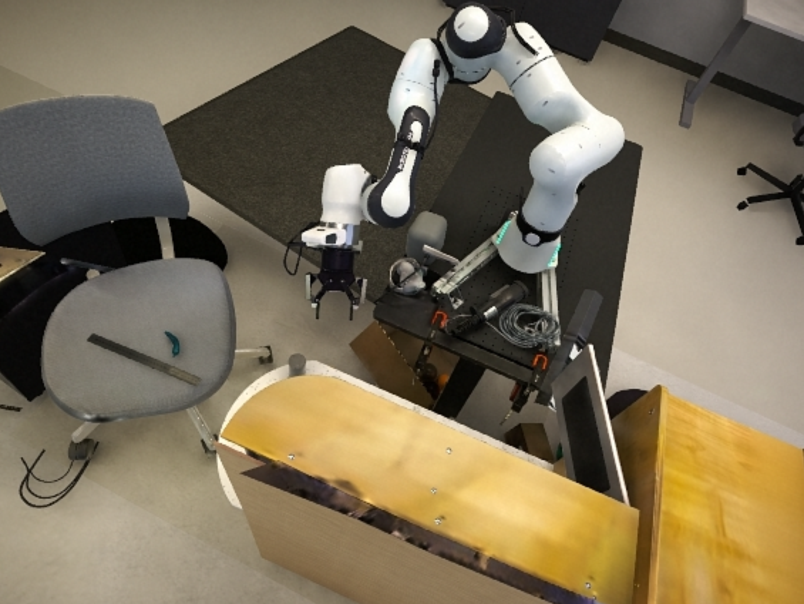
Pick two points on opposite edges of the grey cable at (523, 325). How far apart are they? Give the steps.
Actual span ≈ 12.0 cm
Endpoints: (510, 343), (538, 307)
Span in pixels = √((538 - 510)² + (343 - 307)²) = 46 px
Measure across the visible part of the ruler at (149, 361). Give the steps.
Actual span ≈ 31.9 cm
Endpoints: (89, 336), (199, 382)
Span in pixels = √((199 - 89)² + (382 - 336)²) = 119 px
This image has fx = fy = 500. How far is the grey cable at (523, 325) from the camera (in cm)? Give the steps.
Distance from the camera = focal length × actual span / span in pixels = 500 × 12.0 / 46 = 130.4 cm
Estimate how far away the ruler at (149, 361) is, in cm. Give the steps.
Distance from the camera = focal length × actual span / span in pixels = 500 × 31.9 / 119 = 134.0 cm
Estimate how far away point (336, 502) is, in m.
0.700
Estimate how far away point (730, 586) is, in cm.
71.5
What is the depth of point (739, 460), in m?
0.835
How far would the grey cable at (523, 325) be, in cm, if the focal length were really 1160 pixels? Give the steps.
Distance from the camera = focal length × actual span / span in pixels = 1160 × 12.0 / 46 = 302.6 cm
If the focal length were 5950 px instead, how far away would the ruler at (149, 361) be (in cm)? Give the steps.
Distance from the camera = focal length × actual span / span in pixels = 5950 × 31.9 / 119 = 1595.0 cm
